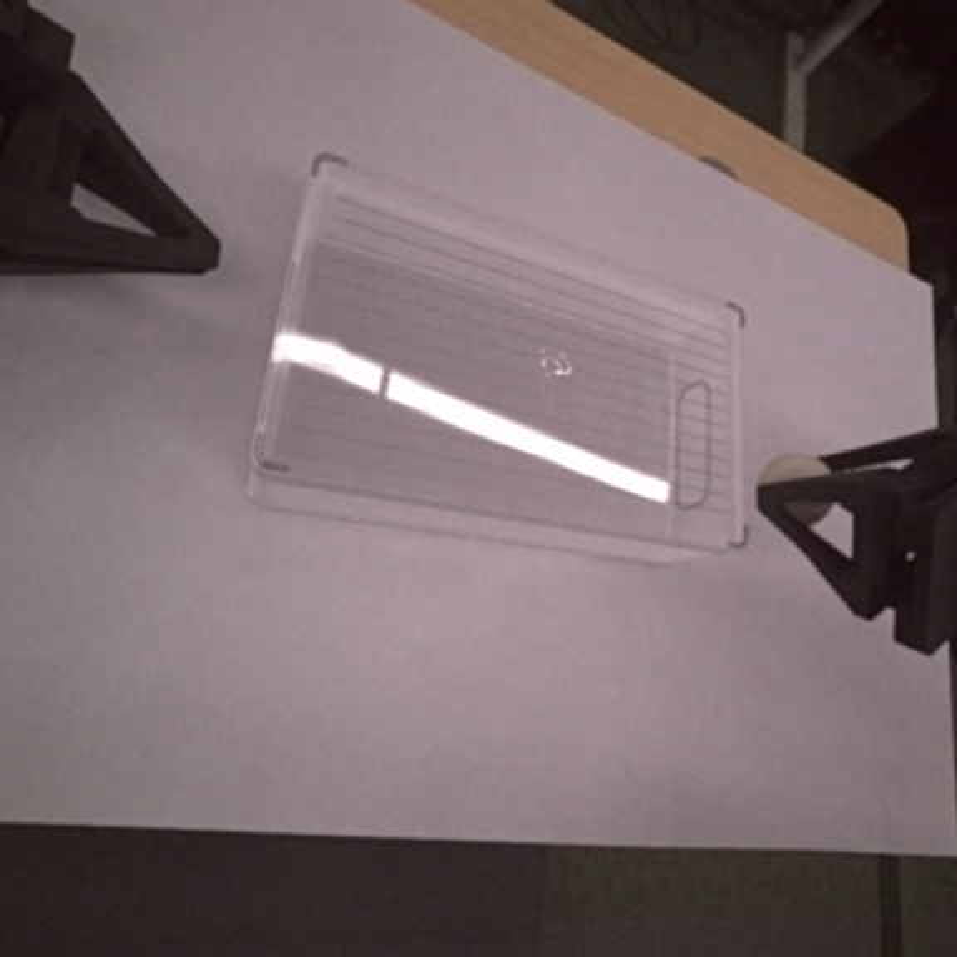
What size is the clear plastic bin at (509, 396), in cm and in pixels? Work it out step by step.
Real span ≈ 25.3 cm
Edges: (276, 327), (745, 396)
Span in the image = √((745 - 276)² + (396 - 327)²) = 474 px
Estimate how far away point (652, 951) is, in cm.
104.3
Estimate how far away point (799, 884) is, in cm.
119.9
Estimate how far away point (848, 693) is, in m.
0.467
